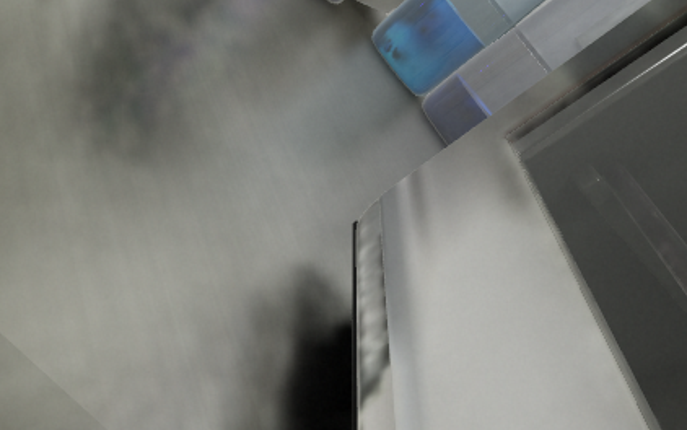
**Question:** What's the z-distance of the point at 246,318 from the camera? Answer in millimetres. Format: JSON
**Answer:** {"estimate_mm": 188}

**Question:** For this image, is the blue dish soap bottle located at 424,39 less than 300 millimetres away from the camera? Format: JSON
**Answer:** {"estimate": false}

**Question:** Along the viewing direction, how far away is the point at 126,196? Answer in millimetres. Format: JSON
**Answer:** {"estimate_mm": 175}

